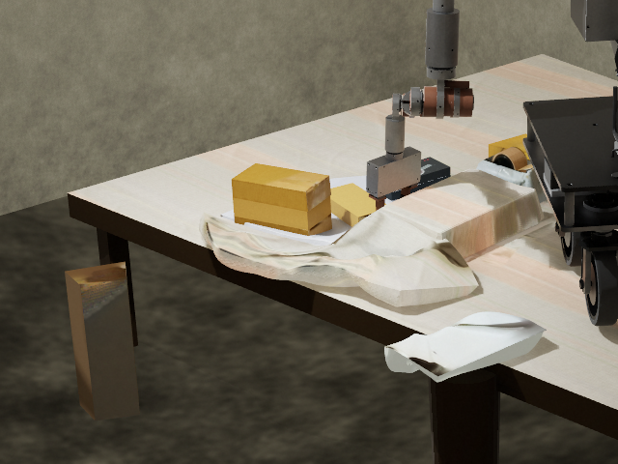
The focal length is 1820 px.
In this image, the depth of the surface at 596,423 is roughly 12 ft.
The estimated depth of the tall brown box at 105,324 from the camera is 15 ft.
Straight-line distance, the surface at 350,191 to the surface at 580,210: 3 ft.
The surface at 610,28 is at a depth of 13 ft.
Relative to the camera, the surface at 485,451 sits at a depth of 13 ft.
